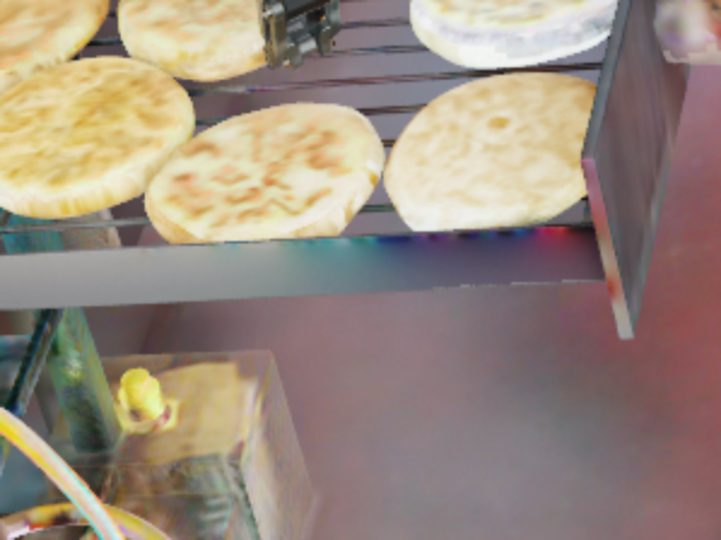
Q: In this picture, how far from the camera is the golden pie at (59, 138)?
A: Roughly 1.79 m.
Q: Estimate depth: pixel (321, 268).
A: Roughly 1.67 m.
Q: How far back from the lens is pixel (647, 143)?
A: Roughly 1.69 m.
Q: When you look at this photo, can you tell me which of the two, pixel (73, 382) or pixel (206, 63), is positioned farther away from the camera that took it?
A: Pixel (73, 382).
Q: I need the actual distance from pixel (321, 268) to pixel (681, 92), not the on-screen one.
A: Roughly 0.23 m.
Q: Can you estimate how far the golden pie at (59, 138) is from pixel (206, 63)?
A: Roughly 0.09 m.
